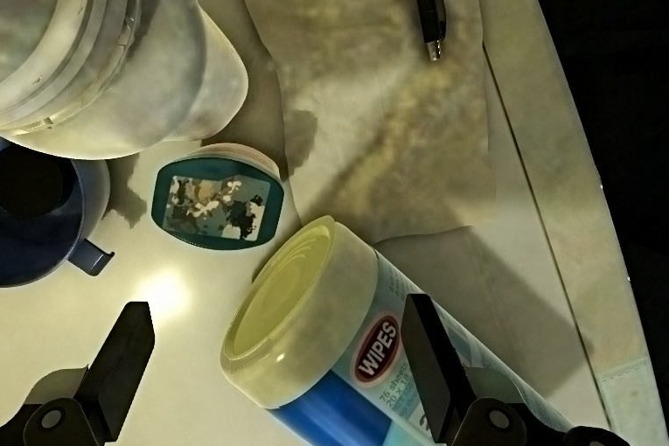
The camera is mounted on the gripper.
Operator: so is the spot at (298,112) left of the tool tip or what
Return a boolean.
Robot: False
Operator: Forward gap along the approach axis between gripper tips and the spot at (298,112), in cm?
Robot: 12.2 cm.
Operator: Please say distance from gripper finger tip until the spot at (245,233). Measure in cm.
Robot: 6.0 cm.
